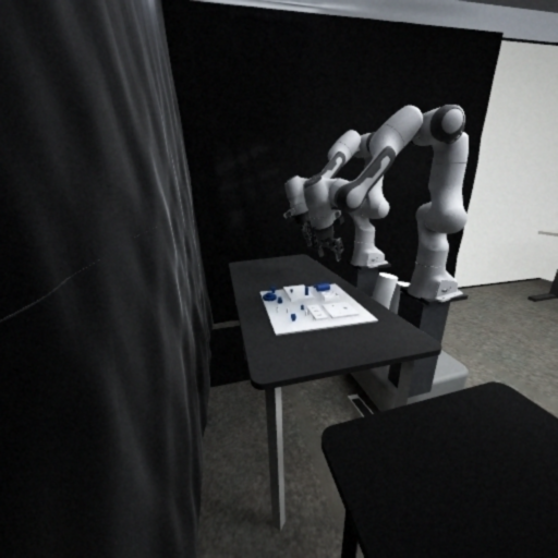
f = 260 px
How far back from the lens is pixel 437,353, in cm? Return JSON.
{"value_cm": 77.9}

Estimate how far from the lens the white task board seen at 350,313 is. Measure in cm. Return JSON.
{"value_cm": 97.6}

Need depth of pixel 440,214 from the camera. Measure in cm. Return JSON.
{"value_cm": 93.3}

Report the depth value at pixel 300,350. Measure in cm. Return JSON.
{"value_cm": 79.0}

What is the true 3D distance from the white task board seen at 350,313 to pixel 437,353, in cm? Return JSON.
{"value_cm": 30.4}

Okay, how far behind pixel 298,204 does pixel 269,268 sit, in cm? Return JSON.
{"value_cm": 29.2}

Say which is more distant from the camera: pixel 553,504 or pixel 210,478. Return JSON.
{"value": "pixel 210,478"}

